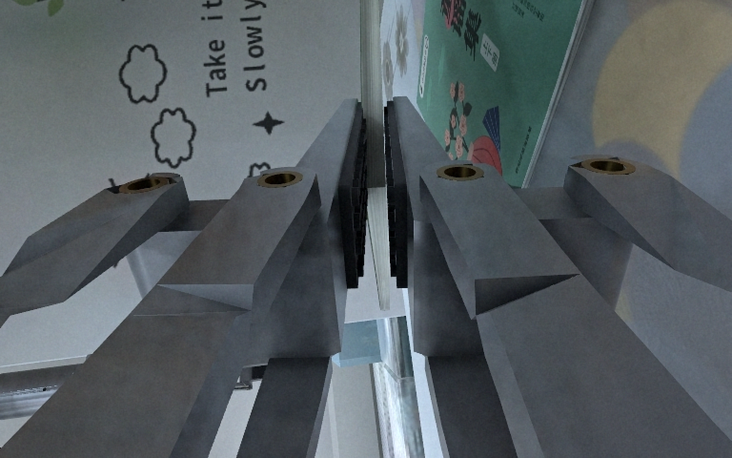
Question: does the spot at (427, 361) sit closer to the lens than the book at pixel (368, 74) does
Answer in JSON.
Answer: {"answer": true}

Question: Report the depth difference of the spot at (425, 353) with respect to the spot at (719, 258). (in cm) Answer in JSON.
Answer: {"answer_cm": 2.6}

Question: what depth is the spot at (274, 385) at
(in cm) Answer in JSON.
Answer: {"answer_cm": 5.8}

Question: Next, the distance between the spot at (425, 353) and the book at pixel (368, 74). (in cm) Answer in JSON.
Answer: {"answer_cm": 8.9}

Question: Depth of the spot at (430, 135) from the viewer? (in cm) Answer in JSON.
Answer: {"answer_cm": 8.5}

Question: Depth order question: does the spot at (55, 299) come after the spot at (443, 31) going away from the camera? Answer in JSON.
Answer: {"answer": false}

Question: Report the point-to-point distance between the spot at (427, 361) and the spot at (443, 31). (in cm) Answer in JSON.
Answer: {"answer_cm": 30.6}

